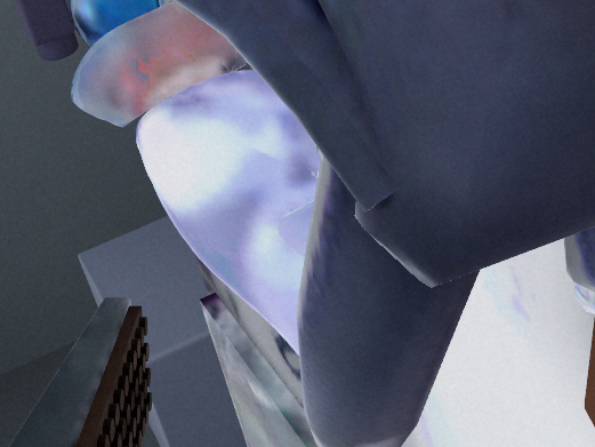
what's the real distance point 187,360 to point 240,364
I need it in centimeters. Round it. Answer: 77 cm.
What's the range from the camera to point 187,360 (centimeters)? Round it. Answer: 183 cm.
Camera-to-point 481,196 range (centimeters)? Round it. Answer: 12 cm.
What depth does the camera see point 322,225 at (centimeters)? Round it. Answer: 16 cm.
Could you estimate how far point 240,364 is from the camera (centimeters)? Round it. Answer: 108 cm.
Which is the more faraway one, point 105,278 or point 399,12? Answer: Point 105,278.
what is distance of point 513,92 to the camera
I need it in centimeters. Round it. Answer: 11 cm.
